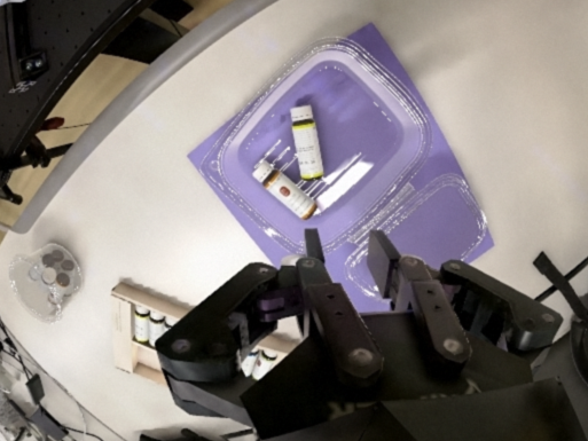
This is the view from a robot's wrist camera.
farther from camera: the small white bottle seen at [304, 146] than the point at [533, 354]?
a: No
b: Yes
b
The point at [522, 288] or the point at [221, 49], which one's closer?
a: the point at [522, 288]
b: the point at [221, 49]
b
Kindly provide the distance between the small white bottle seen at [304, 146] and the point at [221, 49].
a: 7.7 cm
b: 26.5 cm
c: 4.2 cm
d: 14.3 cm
d
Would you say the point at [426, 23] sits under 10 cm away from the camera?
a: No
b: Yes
a
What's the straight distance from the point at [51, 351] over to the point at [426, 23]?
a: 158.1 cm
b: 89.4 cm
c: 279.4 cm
b
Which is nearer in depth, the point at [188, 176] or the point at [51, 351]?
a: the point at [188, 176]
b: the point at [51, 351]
a
